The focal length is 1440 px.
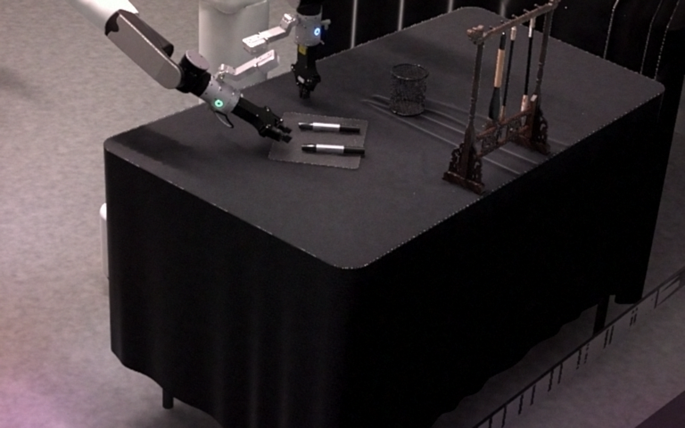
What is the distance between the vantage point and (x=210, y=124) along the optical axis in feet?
10.60

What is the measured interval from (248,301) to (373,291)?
11.70 inches

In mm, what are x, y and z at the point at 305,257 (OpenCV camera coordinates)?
(-72, 84, 2790)

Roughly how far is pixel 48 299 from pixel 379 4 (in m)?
1.30

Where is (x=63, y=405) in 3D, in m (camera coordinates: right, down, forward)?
(-0.679, 0.466, 3.514)

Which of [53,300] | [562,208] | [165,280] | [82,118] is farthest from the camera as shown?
[82,118]

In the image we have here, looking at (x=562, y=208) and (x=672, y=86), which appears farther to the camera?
(x=672, y=86)

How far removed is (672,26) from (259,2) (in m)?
1.01

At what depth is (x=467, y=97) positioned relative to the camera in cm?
342.8

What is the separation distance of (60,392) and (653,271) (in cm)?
175.2

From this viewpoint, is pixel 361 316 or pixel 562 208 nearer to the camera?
pixel 361 316

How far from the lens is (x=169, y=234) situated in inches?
120.23

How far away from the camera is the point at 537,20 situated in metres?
3.90

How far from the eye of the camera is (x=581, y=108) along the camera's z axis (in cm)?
341.3

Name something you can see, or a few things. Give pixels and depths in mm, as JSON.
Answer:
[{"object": "black mesh pen holder", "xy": [396, 105], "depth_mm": 3307}, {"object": "black silver marker", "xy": [334, 127], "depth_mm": 3213}, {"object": "thin black brush", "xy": [512, 44], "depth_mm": 3004}, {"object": "dark brown brush rack", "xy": [532, 139], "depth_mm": 3197}]

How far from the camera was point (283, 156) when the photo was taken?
3110 mm

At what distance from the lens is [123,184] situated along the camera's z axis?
10.168 feet

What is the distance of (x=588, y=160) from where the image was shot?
10.954 feet
